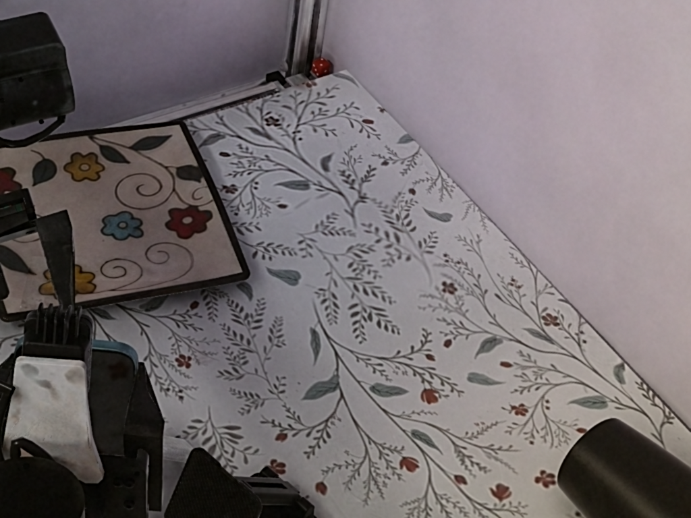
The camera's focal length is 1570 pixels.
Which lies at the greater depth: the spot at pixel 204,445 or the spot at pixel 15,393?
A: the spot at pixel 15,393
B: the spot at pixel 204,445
B: the spot at pixel 204,445
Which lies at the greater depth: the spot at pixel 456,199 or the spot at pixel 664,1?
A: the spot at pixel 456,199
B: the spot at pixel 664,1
A: the spot at pixel 456,199
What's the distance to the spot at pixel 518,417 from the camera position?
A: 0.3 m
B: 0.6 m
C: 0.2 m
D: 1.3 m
D: 1.3 m
